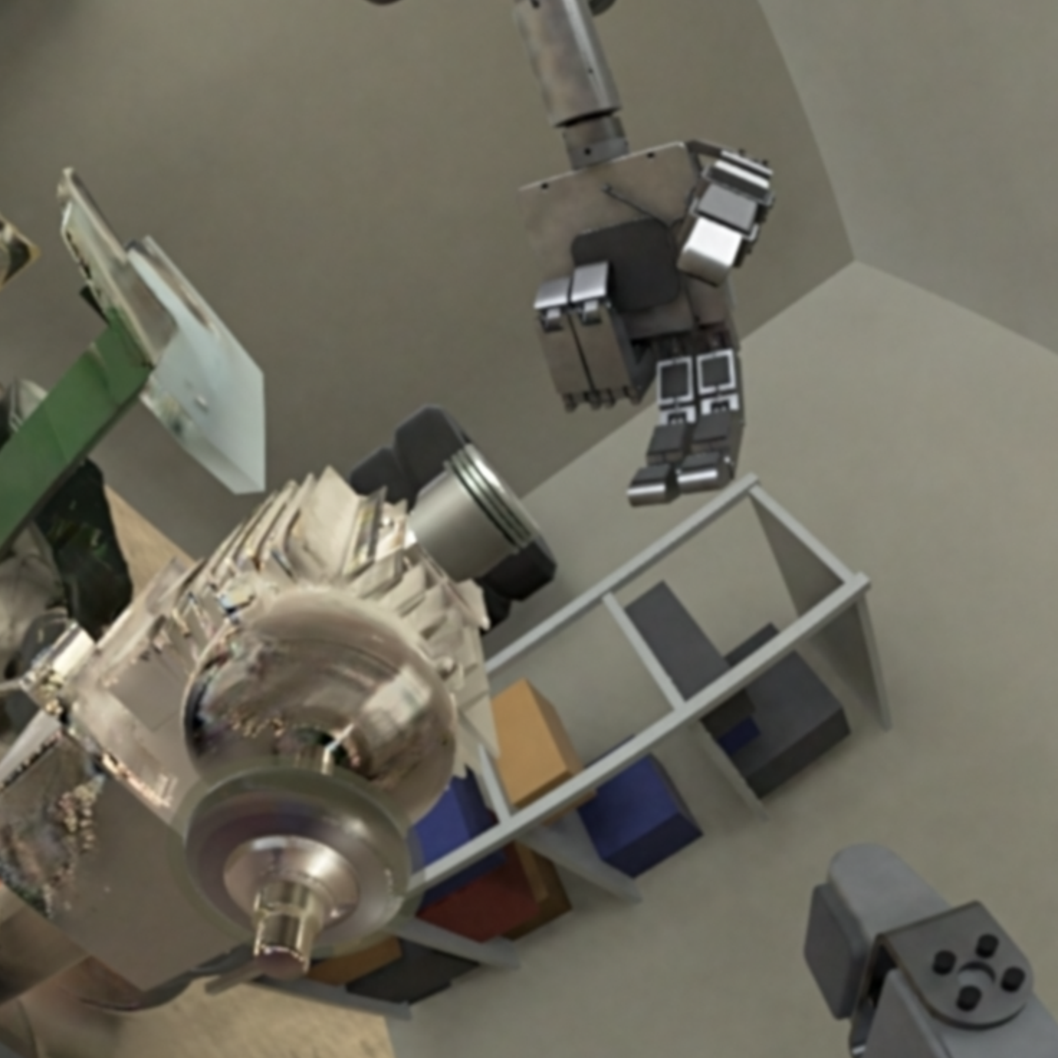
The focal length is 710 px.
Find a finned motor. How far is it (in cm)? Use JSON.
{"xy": [341, 615], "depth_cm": 32.4}
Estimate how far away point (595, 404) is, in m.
0.469
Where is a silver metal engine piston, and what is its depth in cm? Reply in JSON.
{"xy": [485, 526], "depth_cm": 39.0}
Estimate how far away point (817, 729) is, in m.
1.618
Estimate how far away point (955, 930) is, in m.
0.087
